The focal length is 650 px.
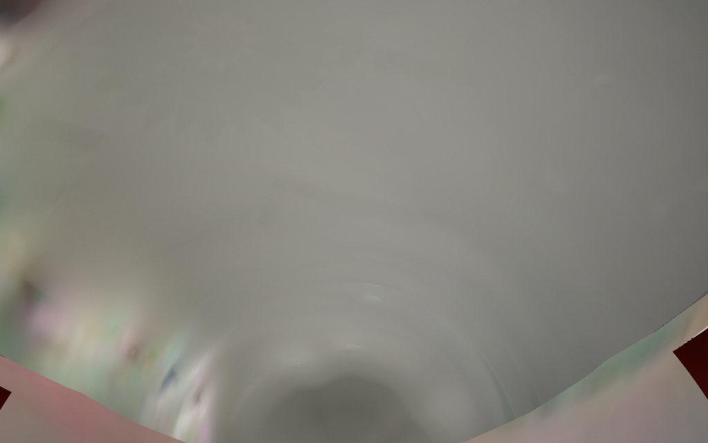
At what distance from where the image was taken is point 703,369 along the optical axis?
0.016m

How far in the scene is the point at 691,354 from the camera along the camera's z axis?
16 millimetres

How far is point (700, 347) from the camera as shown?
0.016 metres

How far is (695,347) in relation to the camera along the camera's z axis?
0.016 m

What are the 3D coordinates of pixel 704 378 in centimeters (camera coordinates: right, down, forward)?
(0.8, 0.4, 1.6)

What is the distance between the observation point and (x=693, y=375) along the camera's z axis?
0.61 inches

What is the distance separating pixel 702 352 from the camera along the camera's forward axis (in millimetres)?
16

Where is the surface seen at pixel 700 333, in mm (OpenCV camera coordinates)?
(9, 3, 16)

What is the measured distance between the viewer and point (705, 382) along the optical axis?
0.016m

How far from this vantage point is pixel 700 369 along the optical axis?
0.051 ft

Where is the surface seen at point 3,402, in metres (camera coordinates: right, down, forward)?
(-0.008, 0.004, 0.015)
